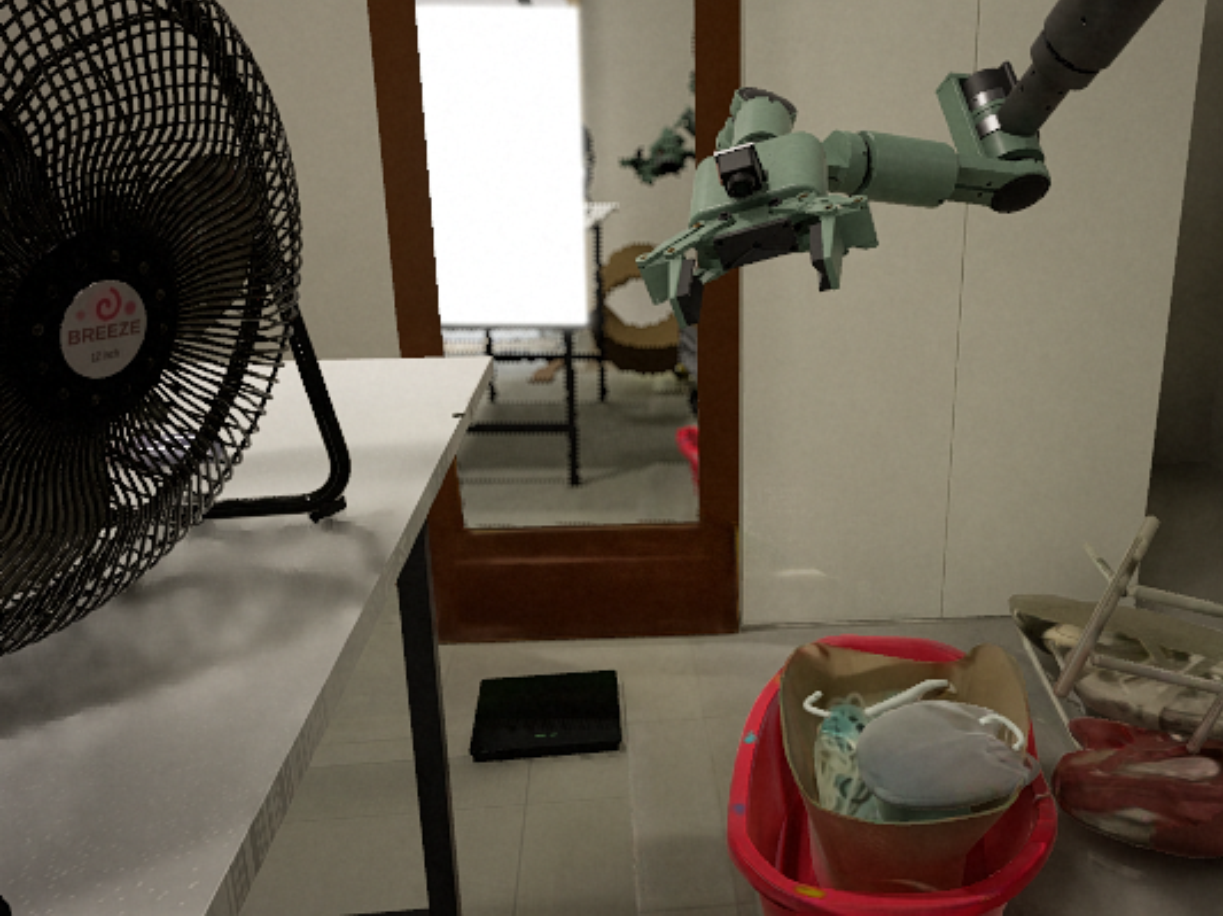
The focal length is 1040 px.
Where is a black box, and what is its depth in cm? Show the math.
Position in the image: (588, 717)
Edge pixels: (475, 721), (619, 710)
Span in pixels = sqrt((619 - 475)^2 + (721 - 710)^2) = 144 px
Actual span: about 26.2 cm
Distance from the camera = focal length * actual span / span in pixels = 1040 * 26.2 / 144 = 189.2 cm
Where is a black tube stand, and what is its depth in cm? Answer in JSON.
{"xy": [324, 414], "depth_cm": 58.3}
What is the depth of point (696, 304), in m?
0.651
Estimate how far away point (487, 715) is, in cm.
190.9
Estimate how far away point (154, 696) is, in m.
0.408
